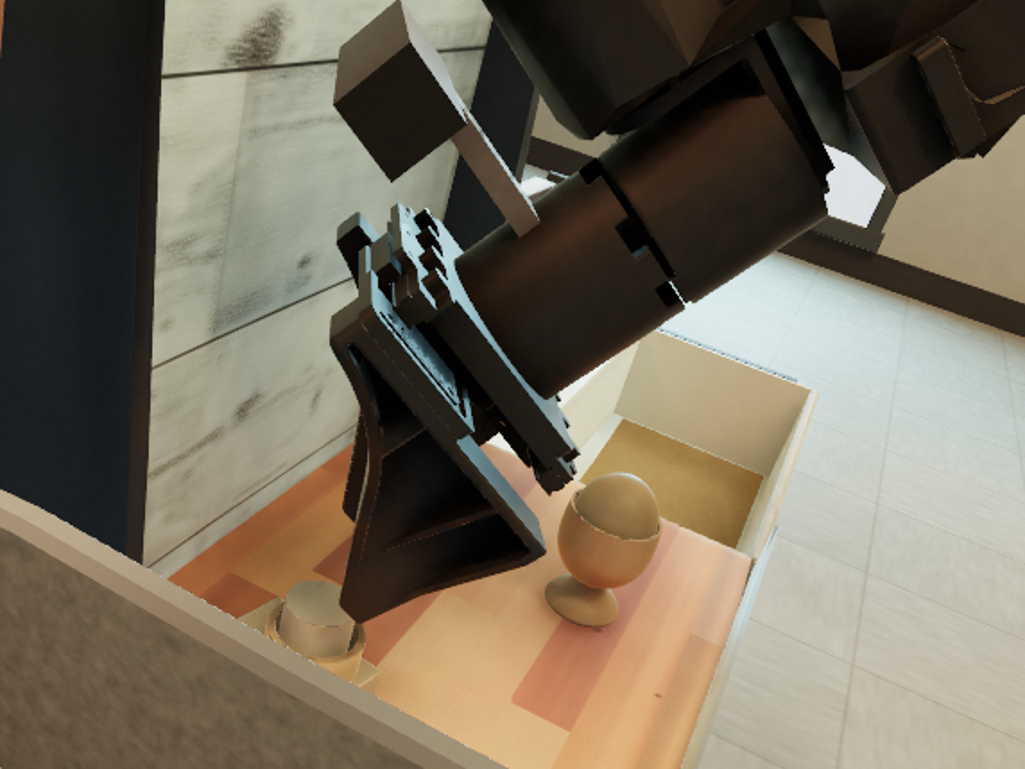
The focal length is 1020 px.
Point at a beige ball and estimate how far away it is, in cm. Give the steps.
Position in the image: (631, 511)
Edge pixels: (586, 487), (659, 523)
Span in pixels = √((659 - 586)² + (523 - 487)²) = 81 px
Real span ≈ 3.9 cm
Distance from the camera = focal length × real span / span in pixels = 1020 × 3.9 / 81 = 49.1 cm
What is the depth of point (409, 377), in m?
0.294
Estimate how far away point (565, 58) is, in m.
0.281
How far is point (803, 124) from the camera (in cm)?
31.1
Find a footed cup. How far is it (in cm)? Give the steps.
Position in the image: (586, 592)
Edge pixels: (557, 547), (634, 579)
Span in pixels = √((634 - 557)² + (579 - 547)²) = 83 px
Real span ≈ 4.1 cm
Distance from the camera = focal length × real span / span in pixels = 1020 × 4.1 / 83 = 50.4 cm
